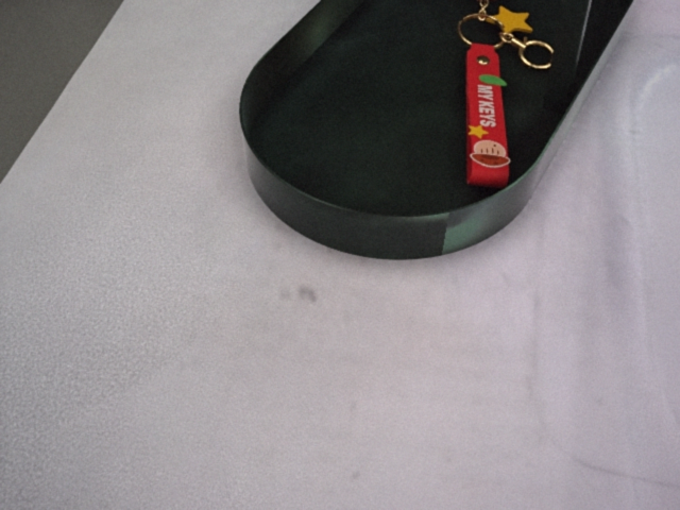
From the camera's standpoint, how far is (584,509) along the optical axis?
0.264 m

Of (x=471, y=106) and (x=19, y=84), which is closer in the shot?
(x=471, y=106)

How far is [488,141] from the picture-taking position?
1.187 ft

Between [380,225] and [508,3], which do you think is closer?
[380,225]

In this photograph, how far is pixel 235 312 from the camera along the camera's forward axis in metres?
0.317

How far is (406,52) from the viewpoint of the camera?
1.397ft

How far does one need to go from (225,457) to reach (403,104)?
0.702ft

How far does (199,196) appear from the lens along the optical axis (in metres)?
0.359

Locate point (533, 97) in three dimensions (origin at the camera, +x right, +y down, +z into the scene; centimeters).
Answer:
(10.6, -8.7, 40.1)

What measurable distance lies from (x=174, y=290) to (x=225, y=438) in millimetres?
75

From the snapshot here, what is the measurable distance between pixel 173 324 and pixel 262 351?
0.135ft

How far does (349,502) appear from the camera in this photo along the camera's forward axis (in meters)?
0.266

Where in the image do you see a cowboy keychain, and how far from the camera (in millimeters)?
[481,157], 354 millimeters

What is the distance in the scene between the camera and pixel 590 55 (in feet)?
1.390

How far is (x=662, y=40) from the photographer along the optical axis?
0.434 metres

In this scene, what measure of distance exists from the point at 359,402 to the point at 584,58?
0.833ft

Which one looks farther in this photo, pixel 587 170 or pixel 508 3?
pixel 508 3

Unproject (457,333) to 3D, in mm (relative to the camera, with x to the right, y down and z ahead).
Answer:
(50, 33, 310)
